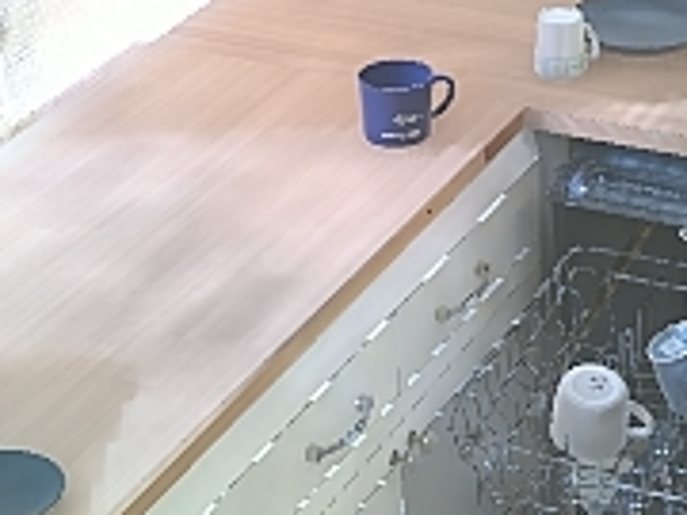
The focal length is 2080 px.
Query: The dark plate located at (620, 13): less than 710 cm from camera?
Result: Yes
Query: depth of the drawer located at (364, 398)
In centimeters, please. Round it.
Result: About 252 cm
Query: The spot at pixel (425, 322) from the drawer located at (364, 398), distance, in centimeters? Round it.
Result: About 19 cm
